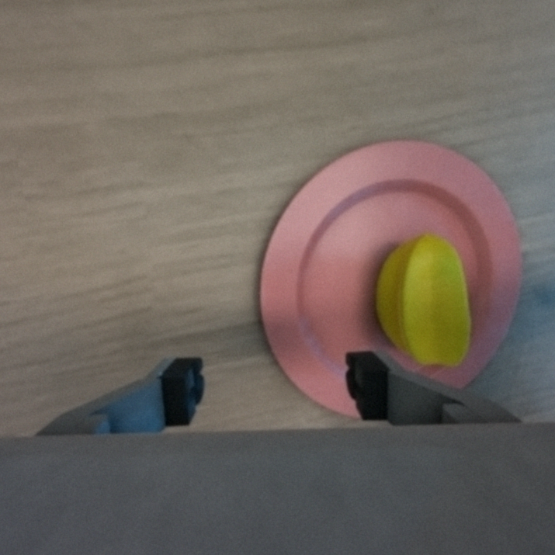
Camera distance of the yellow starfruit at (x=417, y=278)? 157mm.
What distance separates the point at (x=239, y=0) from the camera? 151mm.
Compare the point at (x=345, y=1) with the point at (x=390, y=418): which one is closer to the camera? The point at (x=390, y=418).
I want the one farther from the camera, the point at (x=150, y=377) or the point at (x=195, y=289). The point at (x=195, y=289).
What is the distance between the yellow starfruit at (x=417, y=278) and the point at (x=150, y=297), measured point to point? 205mm.
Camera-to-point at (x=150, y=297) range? 172mm.
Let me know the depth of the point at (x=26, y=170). 144mm.
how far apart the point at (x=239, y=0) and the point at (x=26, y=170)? 198mm.
